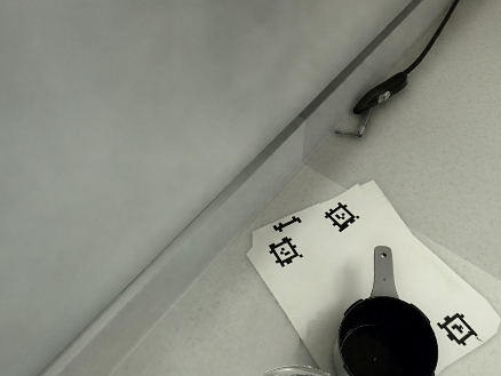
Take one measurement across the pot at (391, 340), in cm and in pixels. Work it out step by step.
Actual size ≈ 11.4 cm
Opposite edges: (344, 312), (437, 355)
Size in the image = √((437 - 344)² + (355 - 312)²) = 102 px
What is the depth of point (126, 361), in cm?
58.8
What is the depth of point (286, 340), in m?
0.604
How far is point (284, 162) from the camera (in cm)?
69.5
